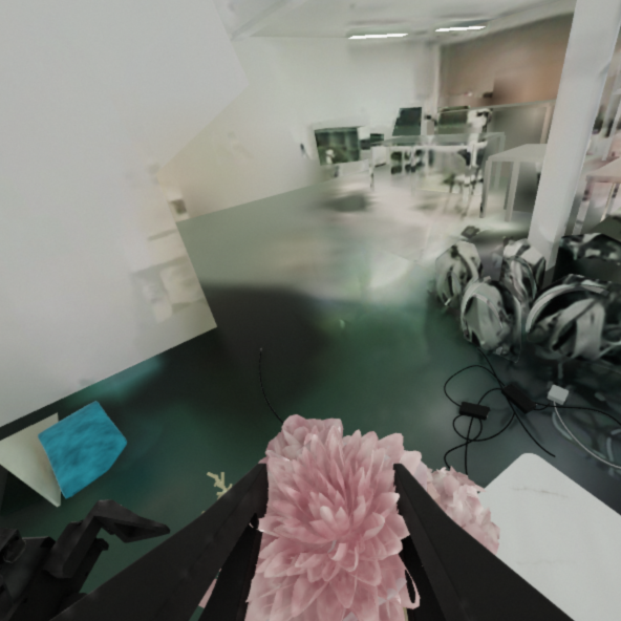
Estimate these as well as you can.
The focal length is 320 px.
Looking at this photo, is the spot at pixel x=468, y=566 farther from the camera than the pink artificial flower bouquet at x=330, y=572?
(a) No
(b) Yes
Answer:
(a)
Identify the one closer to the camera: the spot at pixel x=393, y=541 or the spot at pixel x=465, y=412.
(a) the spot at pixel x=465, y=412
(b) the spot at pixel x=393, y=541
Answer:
(b)
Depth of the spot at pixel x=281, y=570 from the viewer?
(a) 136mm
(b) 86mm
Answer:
(b)
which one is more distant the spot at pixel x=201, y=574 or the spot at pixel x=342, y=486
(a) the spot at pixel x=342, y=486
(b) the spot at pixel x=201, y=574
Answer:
(a)
